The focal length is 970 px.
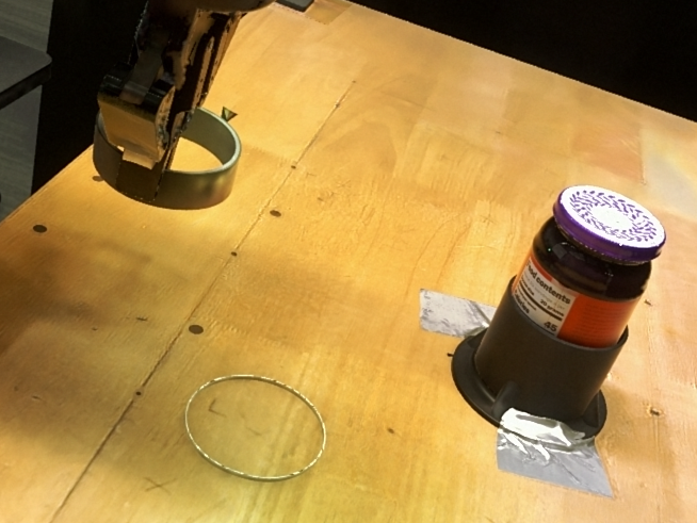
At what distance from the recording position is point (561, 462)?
58.1 centimetres

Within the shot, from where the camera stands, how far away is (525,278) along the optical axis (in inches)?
22.73

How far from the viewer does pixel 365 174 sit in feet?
2.675

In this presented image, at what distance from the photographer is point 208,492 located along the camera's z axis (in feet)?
1.612

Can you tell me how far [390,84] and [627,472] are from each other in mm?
520

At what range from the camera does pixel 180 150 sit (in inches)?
30.15

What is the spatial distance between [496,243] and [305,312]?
210mm

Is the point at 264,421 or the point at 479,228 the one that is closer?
the point at 264,421

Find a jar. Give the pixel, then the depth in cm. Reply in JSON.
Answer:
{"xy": [551, 278], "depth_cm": 55.8}

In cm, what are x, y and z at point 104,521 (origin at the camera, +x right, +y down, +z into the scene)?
(-11.5, 12.3, 46.1)

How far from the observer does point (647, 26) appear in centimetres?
114.5

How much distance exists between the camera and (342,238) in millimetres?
723

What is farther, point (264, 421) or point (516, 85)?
point (516, 85)

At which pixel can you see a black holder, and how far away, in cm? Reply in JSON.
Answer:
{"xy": [524, 361], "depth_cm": 58.1}

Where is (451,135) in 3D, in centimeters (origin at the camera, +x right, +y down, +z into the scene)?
(9.9, -12.0, 92.6)

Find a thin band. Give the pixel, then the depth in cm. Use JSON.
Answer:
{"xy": [208, 458], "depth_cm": 50.6}

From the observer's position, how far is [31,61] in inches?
33.70

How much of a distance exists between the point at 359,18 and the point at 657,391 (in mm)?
625

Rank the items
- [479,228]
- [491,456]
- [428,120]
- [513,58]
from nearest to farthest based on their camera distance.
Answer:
[491,456] < [479,228] < [428,120] < [513,58]

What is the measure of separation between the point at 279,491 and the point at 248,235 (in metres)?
0.236
